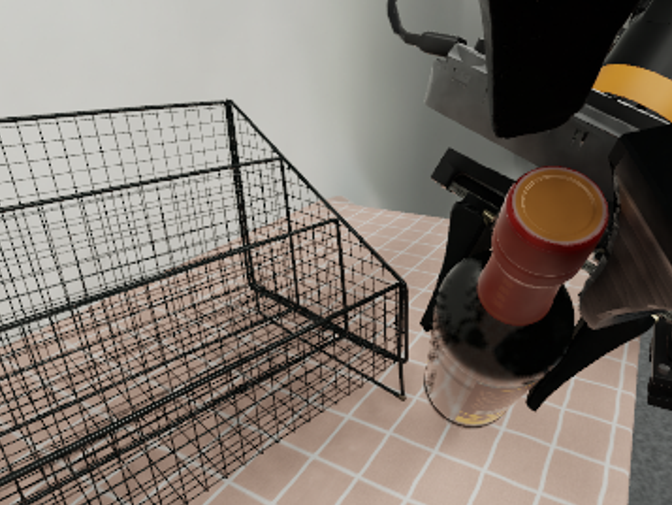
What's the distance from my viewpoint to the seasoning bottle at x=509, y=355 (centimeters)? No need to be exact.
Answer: About 19 cm.
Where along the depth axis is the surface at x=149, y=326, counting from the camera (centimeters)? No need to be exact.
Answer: Maybe 55 cm.
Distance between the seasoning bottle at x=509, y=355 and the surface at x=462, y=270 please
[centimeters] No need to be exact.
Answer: They're about 4 cm apart.
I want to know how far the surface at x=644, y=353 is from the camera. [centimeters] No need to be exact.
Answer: Close to 162 cm.
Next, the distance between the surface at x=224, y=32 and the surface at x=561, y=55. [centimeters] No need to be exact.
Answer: About 67 cm, straight-line.
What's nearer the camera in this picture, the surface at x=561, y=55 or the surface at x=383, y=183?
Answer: The surface at x=561, y=55 is the nearer one.
